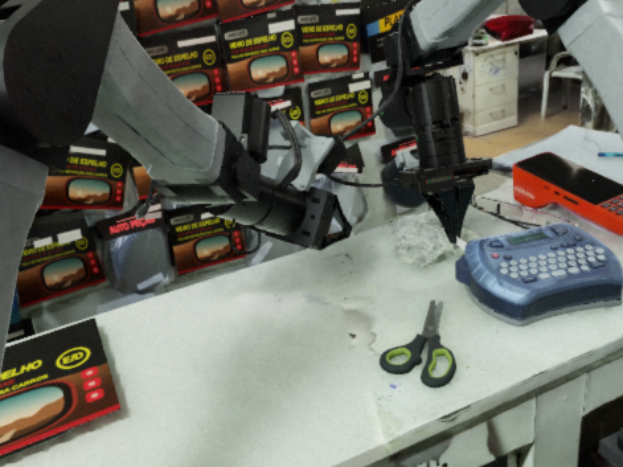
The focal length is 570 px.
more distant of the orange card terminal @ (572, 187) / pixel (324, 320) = The orange card terminal @ (572, 187)
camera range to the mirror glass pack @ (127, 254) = 158.7 centimeters
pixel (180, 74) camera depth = 148.8 centimeters
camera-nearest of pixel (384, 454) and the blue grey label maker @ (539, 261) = Pixel (384, 454)
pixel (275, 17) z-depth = 153.7 centimeters
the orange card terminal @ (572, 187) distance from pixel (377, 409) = 47.3 centimeters
